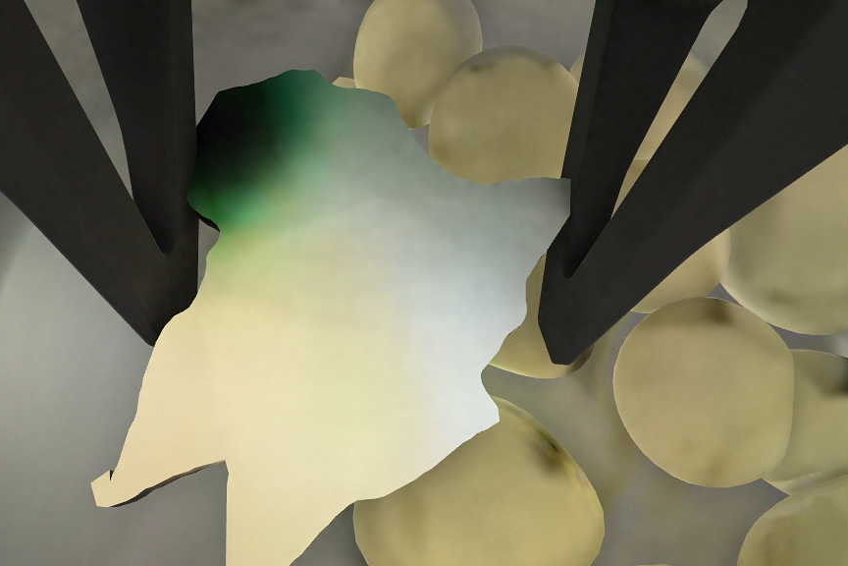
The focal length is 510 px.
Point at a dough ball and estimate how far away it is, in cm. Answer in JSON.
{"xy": [686, 371], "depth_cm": 10.8}
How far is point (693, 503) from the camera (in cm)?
12.5
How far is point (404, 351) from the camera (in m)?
0.07
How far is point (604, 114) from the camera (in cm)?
8.5
